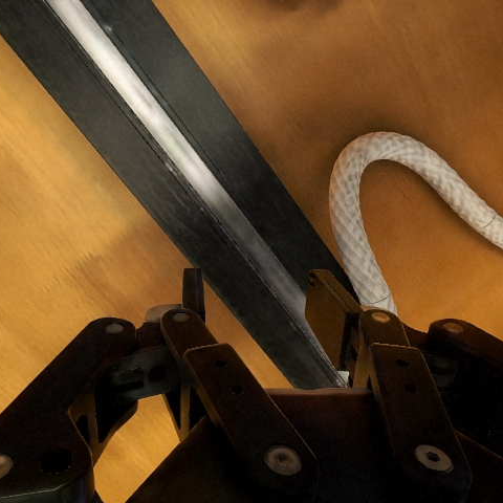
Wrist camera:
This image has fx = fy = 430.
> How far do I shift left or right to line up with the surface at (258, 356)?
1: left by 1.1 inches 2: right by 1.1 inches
2
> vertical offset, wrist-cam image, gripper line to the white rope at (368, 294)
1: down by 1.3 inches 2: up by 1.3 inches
1
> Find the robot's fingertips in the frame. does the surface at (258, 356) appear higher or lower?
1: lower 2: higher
1
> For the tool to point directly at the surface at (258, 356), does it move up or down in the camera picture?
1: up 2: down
2
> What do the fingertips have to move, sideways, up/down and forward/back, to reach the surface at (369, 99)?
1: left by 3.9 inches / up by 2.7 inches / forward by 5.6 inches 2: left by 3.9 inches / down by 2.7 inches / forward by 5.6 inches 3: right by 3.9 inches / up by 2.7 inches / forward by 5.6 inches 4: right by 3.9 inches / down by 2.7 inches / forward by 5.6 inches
3
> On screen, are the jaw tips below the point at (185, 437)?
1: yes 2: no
2
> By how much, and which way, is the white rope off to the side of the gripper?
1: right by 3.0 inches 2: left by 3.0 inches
1
